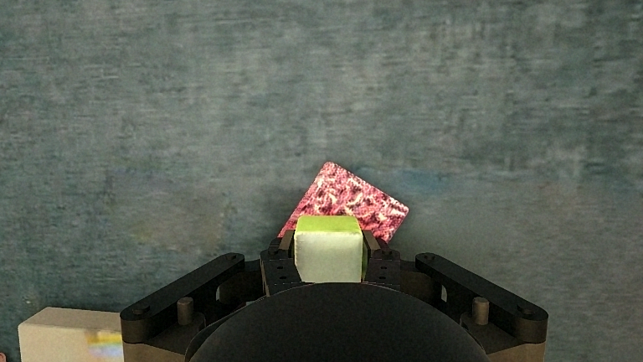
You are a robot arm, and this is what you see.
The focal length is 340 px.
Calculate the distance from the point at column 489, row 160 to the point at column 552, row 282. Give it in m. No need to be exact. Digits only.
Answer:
0.09
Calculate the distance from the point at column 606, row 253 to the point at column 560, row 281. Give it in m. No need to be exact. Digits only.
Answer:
0.03
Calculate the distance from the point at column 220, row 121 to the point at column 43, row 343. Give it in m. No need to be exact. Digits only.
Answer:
0.17
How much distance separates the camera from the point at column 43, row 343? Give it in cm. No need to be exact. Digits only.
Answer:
21
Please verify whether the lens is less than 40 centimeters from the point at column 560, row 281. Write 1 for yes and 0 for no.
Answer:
1
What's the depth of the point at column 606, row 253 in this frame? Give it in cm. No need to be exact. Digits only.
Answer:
22
